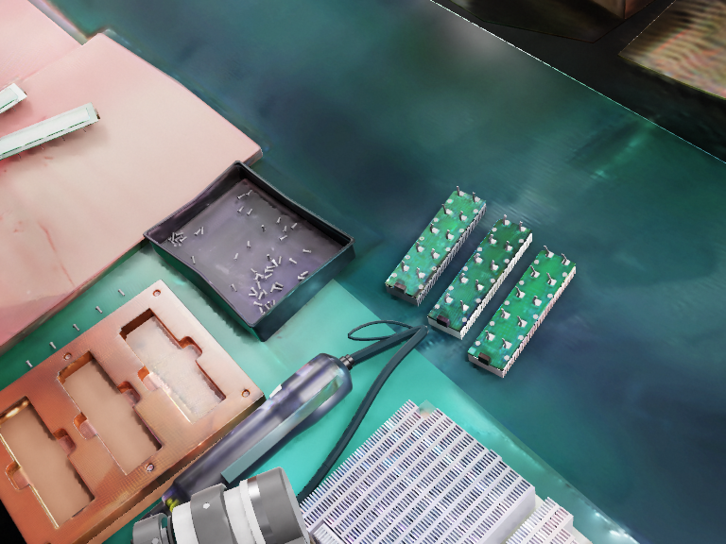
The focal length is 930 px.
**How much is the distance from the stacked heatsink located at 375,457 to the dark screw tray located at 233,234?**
39.9 cm

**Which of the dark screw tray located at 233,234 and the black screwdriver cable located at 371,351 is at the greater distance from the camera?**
the dark screw tray

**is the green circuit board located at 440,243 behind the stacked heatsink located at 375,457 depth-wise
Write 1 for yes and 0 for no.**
1

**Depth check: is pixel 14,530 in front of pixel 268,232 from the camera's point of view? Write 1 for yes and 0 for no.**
0

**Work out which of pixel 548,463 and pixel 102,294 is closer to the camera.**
pixel 548,463

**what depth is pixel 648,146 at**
118.0 cm

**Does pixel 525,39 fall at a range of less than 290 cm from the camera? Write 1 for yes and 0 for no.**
1

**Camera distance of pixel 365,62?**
136.3 cm

